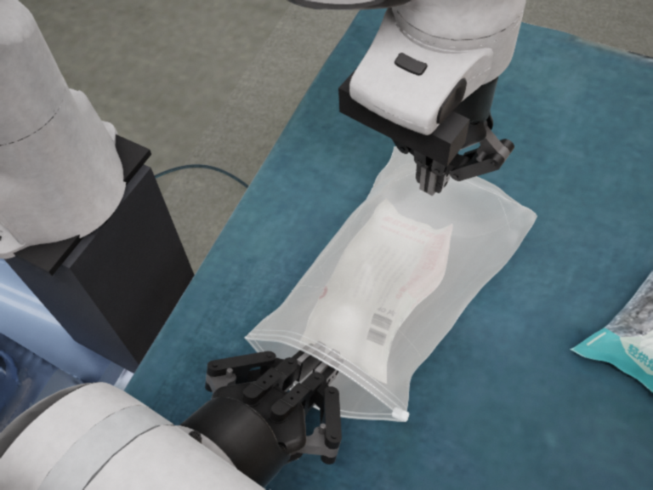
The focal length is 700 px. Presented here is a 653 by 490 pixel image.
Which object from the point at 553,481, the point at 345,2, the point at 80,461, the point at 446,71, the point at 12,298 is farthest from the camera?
the point at 12,298

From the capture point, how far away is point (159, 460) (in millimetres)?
333

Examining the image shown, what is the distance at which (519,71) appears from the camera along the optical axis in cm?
81.6

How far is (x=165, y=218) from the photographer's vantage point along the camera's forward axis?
837 millimetres

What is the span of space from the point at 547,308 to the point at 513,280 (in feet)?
0.137

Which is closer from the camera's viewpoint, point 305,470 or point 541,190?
point 305,470

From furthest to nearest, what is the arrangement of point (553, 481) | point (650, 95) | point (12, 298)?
point (12, 298) > point (650, 95) > point (553, 481)

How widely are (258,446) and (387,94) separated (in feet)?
0.835

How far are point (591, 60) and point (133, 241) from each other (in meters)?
0.568

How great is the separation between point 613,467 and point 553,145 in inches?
13.43

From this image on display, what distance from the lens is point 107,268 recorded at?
766 millimetres

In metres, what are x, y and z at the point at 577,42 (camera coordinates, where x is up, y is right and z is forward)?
(0.240, 0.299, 0.836)

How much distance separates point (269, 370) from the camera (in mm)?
569

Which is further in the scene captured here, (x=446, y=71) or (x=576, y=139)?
(x=576, y=139)

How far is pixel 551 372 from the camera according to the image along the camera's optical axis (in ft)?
2.070

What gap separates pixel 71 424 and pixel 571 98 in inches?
25.79

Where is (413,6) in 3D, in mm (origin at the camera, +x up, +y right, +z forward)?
(149, 54, 439)

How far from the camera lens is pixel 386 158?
0.757 metres

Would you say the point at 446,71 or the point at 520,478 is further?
the point at 520,478

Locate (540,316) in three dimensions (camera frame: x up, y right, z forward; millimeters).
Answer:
(-67, 200, 658)

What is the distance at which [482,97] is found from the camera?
508 mm

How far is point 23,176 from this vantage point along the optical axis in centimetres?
63.6

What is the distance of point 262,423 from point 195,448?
15.1 cm
